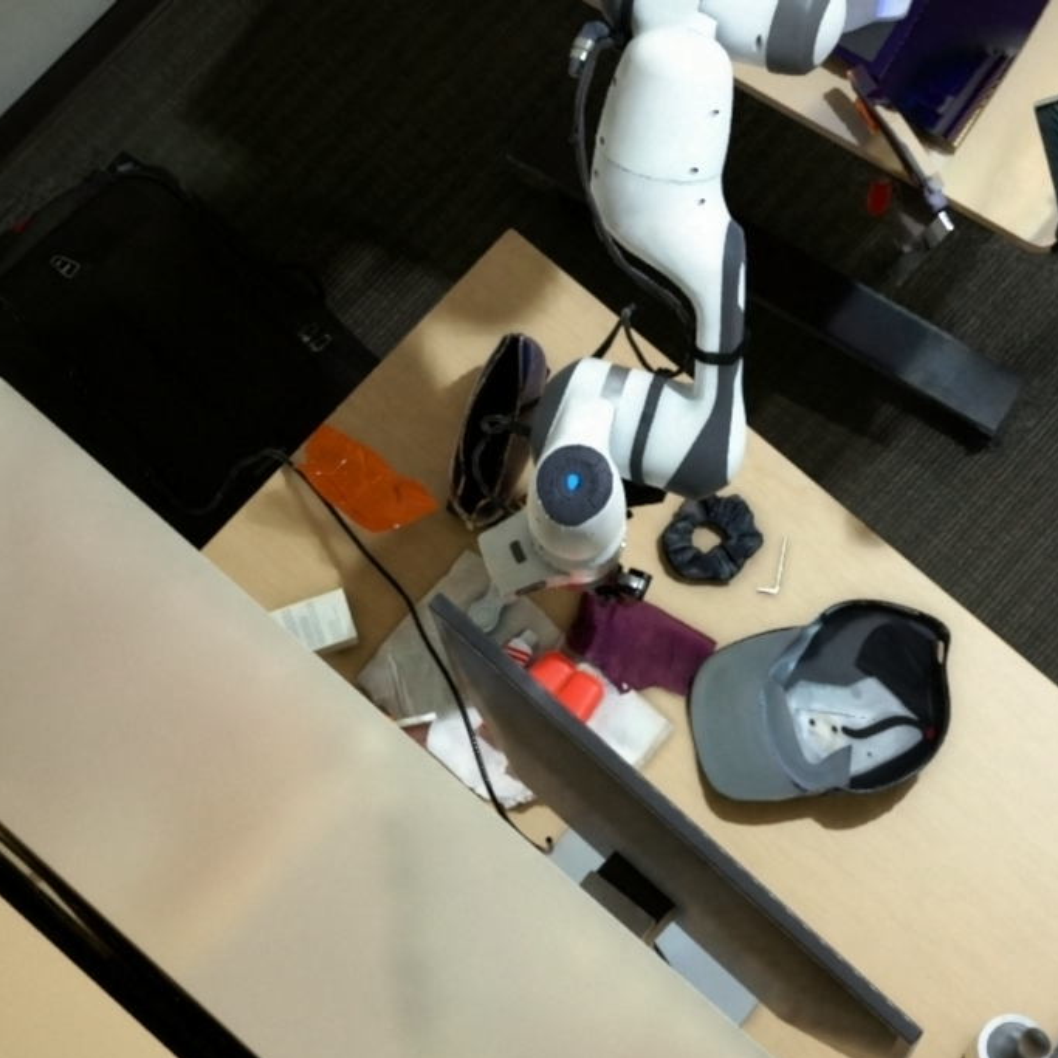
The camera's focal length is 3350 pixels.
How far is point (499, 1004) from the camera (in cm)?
241.7
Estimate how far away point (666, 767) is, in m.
3.240
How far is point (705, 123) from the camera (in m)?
2.790
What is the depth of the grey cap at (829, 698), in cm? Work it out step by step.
Actual size: about 25.2 cm
Edges: (689, 707), (949, 692)
Apparent size = sqrt((949 - 689)^2 + (707 - 692)^2) = 260 px
Distance from the camera = focal length * actual size / apparent size = 3350 * 25.2 / 260 = 324.7 cm
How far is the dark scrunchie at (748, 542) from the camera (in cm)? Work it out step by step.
Actual size: about 10.0 cm
Edges: (661, 537), (763, 537)
Apparent size = 763 - 661 = 102 px
Distance from the camera = focal length * actual size / apparent size = 3350 * 10.0 / 102 = 328.4 cm
